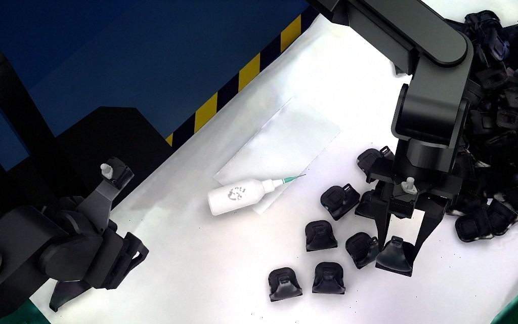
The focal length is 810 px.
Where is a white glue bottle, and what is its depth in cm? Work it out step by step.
Position in the image: (242, 188)
Endpoints: (208, 204), (263, 187)
Size in pixels = √((263 - 208)² + (204 - 187)²) = 58 px
Real size ≈ 7.8 cm
Distance = focal length × real size / size in pixels = 810 × 7.8 / 58 = 108.9 cm
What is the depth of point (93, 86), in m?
2.246
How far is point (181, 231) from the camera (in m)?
1.119
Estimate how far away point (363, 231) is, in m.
1.097
